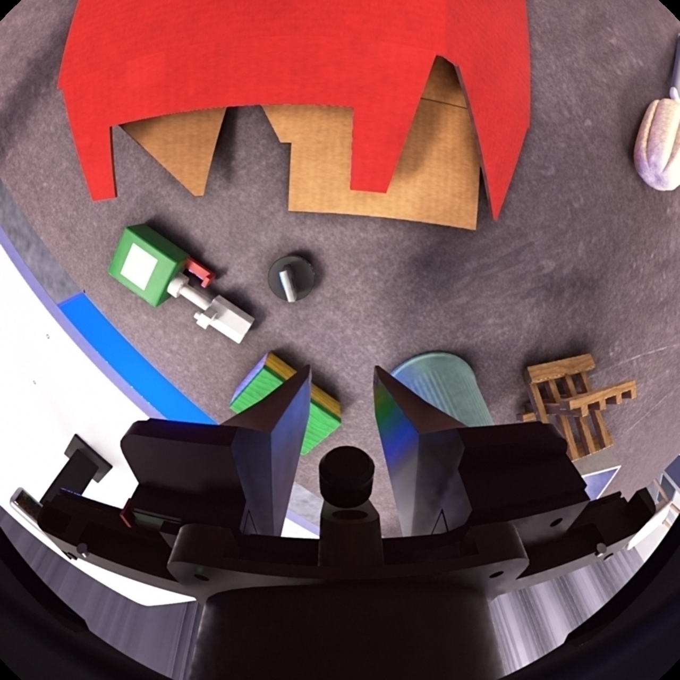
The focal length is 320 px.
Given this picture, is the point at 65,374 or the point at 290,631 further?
the point at 65,374

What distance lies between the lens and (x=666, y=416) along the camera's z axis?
307 mm

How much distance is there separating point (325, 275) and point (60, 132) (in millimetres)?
256

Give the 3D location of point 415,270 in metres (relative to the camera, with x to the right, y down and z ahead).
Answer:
(0.052, -0.048, 0.213)

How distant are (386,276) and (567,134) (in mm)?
191

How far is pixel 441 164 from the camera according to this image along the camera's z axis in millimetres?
173

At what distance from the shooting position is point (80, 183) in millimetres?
170

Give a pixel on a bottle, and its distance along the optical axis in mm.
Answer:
[157,264], 179 mm

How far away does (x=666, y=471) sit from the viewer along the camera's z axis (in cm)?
84.2

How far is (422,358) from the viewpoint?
0.234 meters

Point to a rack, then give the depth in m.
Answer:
[561,369], 0.234 m

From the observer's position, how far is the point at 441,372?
0.218 metres

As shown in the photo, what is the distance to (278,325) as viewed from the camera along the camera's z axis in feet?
0.743

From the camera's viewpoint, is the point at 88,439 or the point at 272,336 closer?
the point at 272,336

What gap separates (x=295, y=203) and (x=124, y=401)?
238 mm

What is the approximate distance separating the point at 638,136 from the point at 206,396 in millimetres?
433

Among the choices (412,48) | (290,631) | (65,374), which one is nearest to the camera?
(290,631)

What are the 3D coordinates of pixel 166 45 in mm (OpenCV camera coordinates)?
(-80, -136, 87)

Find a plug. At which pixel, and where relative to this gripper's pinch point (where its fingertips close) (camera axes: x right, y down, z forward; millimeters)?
[283, 279], offset (-33, -52, 43)

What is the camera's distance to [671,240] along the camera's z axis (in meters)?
0.199
